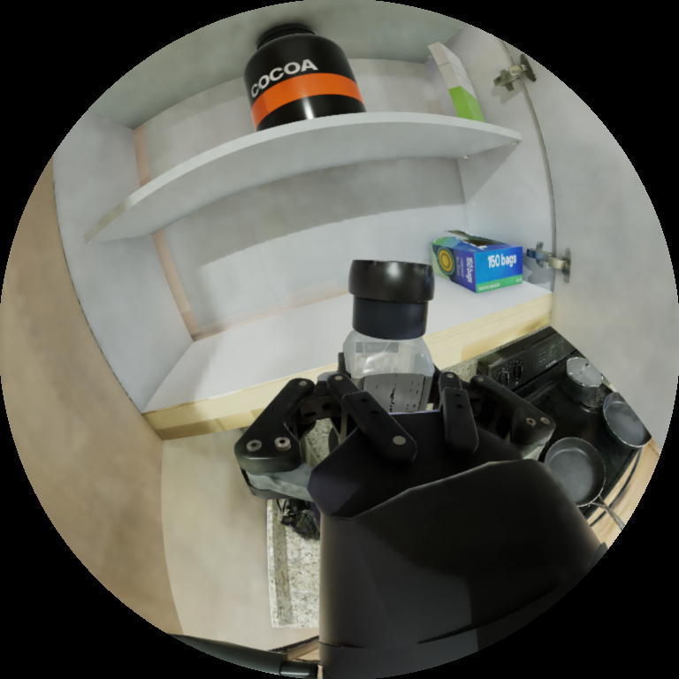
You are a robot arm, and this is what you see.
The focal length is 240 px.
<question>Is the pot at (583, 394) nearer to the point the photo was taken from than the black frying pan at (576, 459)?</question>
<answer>no</answer>
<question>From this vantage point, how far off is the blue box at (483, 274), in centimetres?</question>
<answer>36.5</answer>
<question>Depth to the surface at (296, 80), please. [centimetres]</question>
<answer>18.0</answer>
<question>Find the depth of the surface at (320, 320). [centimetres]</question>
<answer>43.4</answer>
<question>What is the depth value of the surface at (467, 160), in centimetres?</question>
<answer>39.4</answer>
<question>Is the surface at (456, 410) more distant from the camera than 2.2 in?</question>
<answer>yes</answer>
